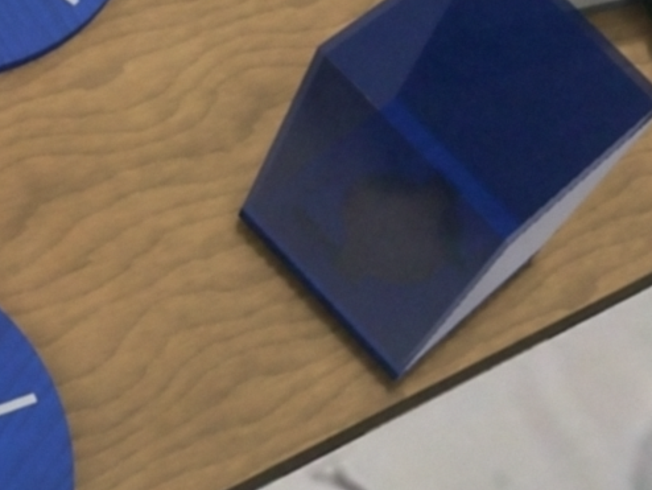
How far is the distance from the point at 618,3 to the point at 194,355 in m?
0.167

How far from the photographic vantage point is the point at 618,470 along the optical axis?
37.4 centimetres

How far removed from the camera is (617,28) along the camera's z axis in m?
0.435

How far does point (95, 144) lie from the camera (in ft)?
1.230

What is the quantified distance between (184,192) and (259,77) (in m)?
0.041

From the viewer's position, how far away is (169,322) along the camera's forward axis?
1.180ft

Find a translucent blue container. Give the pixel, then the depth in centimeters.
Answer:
(425, 185), 30.8 centimeters

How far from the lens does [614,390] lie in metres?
0.384

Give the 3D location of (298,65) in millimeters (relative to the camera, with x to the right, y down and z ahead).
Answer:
(-7, -47, 400)

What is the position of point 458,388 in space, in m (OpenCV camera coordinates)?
(0.032, 0.035, 0.372)

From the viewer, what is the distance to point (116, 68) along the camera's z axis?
386mm

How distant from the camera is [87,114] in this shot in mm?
378

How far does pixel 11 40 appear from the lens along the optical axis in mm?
377
